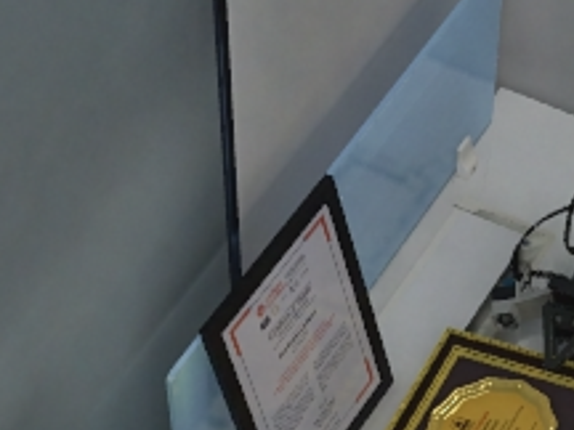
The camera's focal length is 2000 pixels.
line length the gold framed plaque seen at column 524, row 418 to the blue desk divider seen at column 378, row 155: 0.35 m.
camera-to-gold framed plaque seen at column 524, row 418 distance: 2.28 m.
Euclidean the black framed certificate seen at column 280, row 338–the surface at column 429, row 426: 0.24 m.
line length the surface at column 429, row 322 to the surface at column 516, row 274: 0.12 m.
